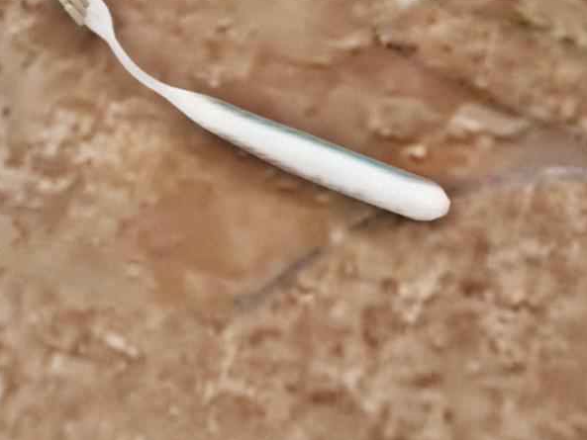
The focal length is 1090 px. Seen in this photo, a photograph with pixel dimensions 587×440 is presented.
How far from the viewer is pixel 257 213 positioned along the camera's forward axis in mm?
263

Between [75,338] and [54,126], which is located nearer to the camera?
[75,338]

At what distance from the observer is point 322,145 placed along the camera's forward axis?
0.845 feet

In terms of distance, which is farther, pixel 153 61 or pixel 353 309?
pixel 153 61

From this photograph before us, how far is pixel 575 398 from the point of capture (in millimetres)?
233

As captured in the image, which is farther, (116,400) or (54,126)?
(54,126)

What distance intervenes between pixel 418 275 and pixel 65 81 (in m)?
0.109

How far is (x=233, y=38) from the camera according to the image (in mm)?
282

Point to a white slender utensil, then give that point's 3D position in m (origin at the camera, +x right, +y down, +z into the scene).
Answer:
[347, 166], at (0.013, -0.012, 0.254)

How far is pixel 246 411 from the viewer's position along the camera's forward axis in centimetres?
24.6

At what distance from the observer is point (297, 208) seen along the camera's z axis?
261 millimetres

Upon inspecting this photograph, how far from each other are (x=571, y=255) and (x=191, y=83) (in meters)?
0.105

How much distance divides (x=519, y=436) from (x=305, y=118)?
3.64 inches

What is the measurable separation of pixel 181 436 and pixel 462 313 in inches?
2.73

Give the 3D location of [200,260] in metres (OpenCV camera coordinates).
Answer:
(-0.022, 0.010, 0.261)

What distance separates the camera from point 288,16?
0.282 metres

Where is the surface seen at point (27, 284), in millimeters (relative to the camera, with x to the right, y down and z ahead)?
(-66, 16, 268)

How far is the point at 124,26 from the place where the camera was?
0.290 m
